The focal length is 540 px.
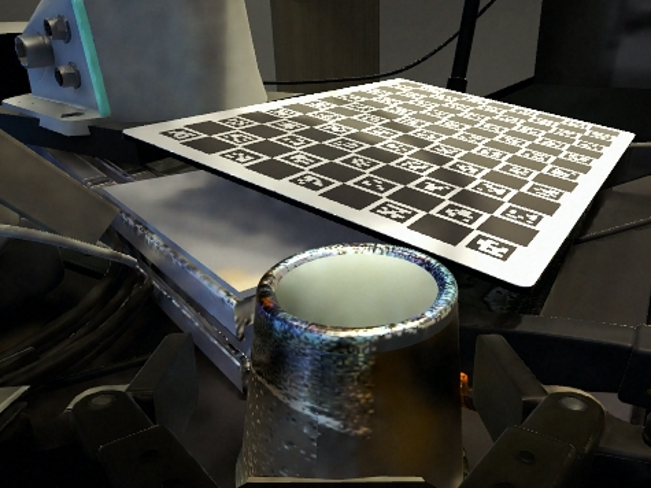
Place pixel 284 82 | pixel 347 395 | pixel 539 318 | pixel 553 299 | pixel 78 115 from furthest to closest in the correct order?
pixel 284 82 → pixel 78 115 → pixel 553 299 → pixel 539 318 → pixel 347 395

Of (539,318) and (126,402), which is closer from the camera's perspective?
(126,402)

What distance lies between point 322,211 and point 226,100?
20.0 cm

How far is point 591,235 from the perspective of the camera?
12.79 inches

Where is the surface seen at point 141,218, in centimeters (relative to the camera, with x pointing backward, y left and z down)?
(-25.0, 8.5, -1.2)

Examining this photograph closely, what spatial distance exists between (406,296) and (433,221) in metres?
0.070

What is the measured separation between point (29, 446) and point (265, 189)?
13.3 centimetres

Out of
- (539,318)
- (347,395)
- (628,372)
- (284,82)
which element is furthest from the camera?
(284,82)

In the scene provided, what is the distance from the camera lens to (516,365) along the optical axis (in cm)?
13.0

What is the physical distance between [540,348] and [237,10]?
31.2 centimetres

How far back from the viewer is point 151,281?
0.850 feet

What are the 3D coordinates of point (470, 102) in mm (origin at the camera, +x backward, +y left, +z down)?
(-429, -117, -114)

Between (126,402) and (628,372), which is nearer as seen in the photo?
(126,402)

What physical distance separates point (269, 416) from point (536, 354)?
3.65 inches

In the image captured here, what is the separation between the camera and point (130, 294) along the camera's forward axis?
0.253 metres

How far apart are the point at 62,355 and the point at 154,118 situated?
0.195 metres

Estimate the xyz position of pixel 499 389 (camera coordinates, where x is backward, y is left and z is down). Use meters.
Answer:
(-0.131, -0.043, 0.036)

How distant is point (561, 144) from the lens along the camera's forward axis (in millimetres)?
341

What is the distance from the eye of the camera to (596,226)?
348mm

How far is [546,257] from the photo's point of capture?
0.627 feet

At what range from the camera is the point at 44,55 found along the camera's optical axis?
0.384m

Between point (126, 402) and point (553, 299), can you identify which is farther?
point (553, 299)

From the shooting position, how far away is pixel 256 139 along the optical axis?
0.274m
